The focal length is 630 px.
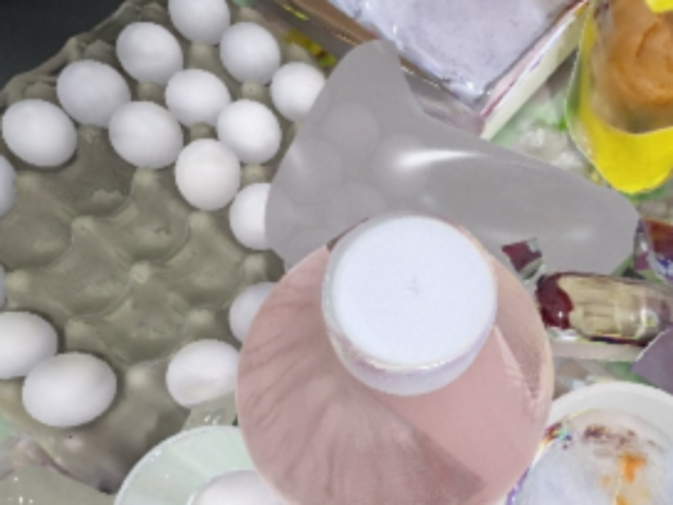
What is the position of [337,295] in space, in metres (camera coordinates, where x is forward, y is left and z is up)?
(0.158, -0.002, -0.011)

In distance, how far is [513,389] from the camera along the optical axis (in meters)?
0.213

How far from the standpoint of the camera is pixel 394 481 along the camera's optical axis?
21.1 centimetres

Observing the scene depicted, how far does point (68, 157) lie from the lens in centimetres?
51.0

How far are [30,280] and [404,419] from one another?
33.6 cm

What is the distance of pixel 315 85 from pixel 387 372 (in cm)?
37.0

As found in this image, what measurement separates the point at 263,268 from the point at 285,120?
0.425 feet

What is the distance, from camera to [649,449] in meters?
0.411

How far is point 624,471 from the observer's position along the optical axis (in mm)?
405

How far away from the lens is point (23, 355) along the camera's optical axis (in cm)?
43.7

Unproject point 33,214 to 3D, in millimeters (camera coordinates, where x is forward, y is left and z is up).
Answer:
(499, 190, 25)

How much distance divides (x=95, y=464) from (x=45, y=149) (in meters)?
0.208

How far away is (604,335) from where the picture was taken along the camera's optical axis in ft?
1.248

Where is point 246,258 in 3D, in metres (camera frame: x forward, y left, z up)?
(0.464, 0.053, -0.005)

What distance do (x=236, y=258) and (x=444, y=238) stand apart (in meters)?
0.331

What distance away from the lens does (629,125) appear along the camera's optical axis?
0.442 m

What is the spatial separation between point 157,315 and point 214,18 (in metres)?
0.223

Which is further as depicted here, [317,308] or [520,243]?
[520,243]

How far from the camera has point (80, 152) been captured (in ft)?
1.647
